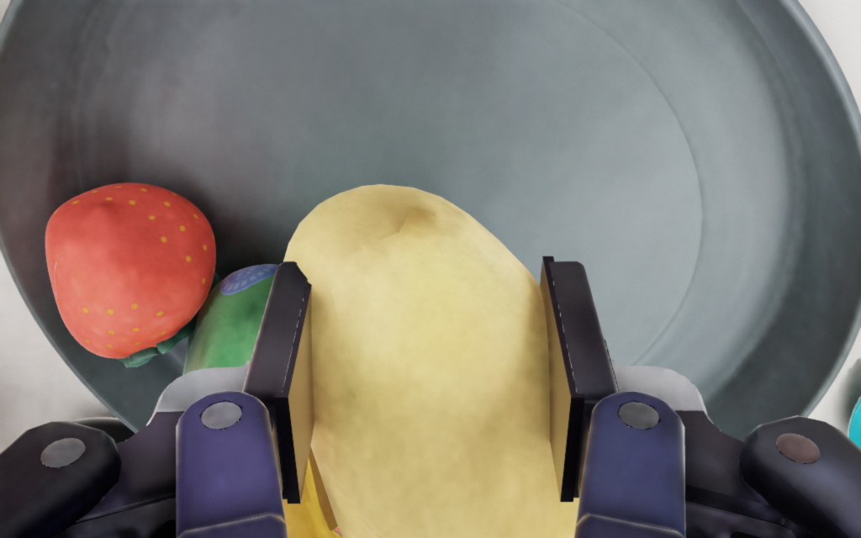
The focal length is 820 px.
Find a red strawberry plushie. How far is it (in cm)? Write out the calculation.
Location: (107, 295)
Endpoints: (113, 184), (156, 354)
Span in the image = sqrt((156 - 113)^2 + (354 - 184)^2) = 175 px
Physical span ≈ 5.4 cm
Depth = focal length * physical span / span in the image = 820 * 5.4 / 175 = 25.3 cm
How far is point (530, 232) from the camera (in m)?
0.25
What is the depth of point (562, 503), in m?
0.14
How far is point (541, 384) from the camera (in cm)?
13.5
